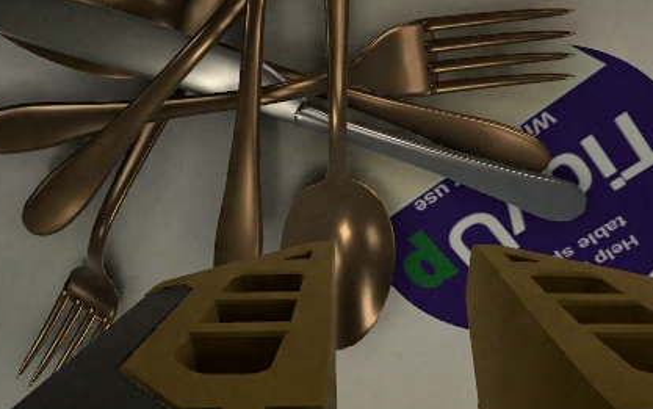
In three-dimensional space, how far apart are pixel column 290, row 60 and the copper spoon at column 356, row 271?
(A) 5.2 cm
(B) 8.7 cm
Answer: B
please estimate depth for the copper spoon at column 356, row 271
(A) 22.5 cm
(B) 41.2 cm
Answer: A
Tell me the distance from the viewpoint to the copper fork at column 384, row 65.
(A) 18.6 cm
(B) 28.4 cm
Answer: A
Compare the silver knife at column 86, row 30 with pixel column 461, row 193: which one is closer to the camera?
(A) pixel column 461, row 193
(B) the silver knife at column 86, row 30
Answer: B
